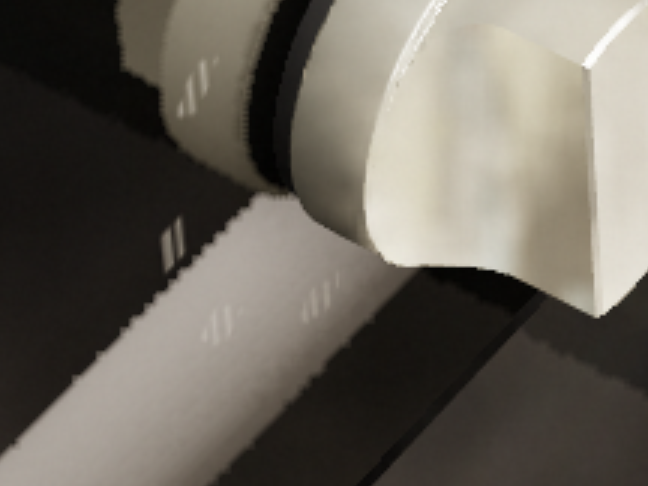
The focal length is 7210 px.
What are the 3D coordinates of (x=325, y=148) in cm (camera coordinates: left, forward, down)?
(0.0, 67.0, -0.9)

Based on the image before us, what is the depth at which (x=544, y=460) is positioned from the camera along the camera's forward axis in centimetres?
76.1

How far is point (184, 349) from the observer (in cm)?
68.1

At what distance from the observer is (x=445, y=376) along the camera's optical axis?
2.402 feet

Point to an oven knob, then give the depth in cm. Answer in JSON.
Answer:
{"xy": [466, 28], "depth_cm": 66.3}

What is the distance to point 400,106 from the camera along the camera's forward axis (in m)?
0.667

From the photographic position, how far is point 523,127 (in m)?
0.670

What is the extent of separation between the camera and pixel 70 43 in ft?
2.089

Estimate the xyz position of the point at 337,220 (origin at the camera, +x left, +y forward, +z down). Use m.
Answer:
(-0.001, 0.677, -0.002)

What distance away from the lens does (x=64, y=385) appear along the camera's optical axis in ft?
2.180

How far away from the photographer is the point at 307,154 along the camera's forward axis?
2.205 feet

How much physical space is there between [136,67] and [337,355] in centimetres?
6.9
